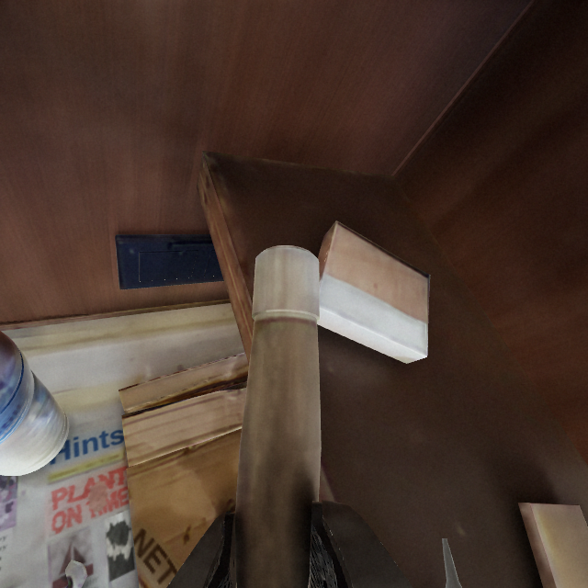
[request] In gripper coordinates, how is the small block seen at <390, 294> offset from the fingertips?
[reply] 60 millimeters to the right / 34 millimeters up / 97 millimeters forward
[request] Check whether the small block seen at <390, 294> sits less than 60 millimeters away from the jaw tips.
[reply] Nope
